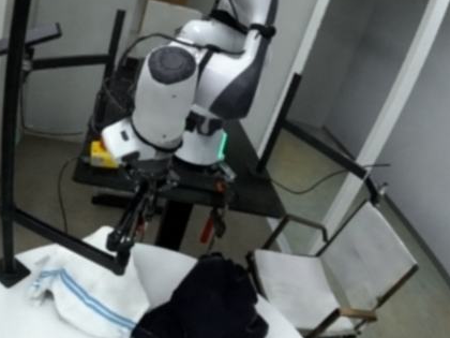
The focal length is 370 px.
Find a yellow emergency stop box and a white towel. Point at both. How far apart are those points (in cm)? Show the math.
Yellow emergency stop box: pixel (100, 162), depth: about 93.5 cm
White towel: pixel (119, 300), depth: about 77.9 cm
Offset across the image: about 32.5 cm
Depth offset = 93.5 - 77.9 = 15.6 cm
Total distance = sqrt(offset across the image^2 + depth offset^2) = sqrt(32.5^2 + 15.6^2) = 36.1 cm
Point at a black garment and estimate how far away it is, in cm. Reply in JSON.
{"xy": [206, 334], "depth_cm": 70.5}
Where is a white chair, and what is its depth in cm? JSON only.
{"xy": [305, 291], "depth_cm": 148.9}
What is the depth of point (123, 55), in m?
0.500
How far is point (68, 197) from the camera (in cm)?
219.7
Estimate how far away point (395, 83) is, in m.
1.468
